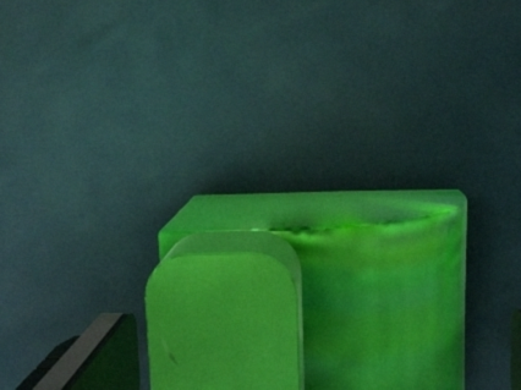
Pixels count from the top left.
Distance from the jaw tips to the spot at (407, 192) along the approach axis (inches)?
0.3 inches
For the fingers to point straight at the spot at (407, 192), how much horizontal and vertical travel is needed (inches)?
Right: 0.8 inches and up: 1.3 inches
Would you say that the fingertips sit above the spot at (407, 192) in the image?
No
